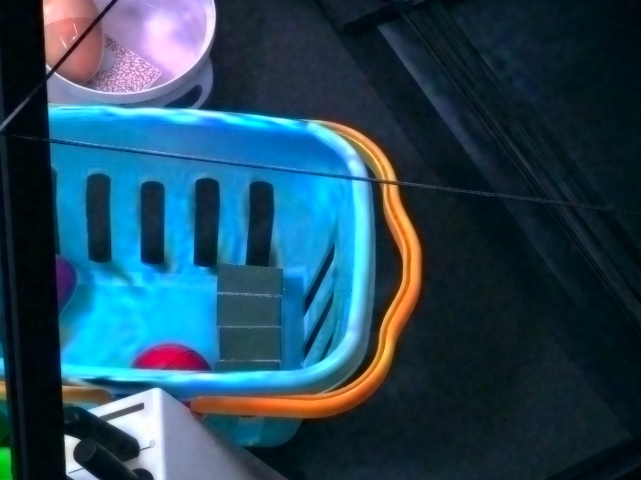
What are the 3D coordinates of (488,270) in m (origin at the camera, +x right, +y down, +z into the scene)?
(0.100, 0.018, 2.249)

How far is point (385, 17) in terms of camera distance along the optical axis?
92.43 inches

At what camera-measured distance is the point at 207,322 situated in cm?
222.0

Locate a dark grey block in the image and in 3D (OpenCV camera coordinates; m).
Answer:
(236,350), at (-0.048, 0.063, 2.166)

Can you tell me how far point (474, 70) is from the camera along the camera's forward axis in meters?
2.31

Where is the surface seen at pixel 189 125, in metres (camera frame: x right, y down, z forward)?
(-0.075, -0.065, 2.145)

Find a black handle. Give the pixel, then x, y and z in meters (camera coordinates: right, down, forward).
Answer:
[117,473], at (-0.107, 0.123, 1.990)

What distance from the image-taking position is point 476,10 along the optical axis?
2353 mm

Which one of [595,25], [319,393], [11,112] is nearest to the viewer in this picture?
[11,112]

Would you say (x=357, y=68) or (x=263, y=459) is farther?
(x=357, y=68)

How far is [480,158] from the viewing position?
2.29 metres

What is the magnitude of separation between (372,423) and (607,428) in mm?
137

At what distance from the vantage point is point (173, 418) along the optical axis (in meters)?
2.04

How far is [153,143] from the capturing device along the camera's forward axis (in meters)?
2.16

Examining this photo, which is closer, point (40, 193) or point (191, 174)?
point (40, 193)

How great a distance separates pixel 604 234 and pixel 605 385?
9.4 centimetres

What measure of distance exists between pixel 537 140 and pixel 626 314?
0.411 ft

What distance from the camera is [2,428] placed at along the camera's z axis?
2.17 metres

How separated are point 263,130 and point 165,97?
0.13 meters
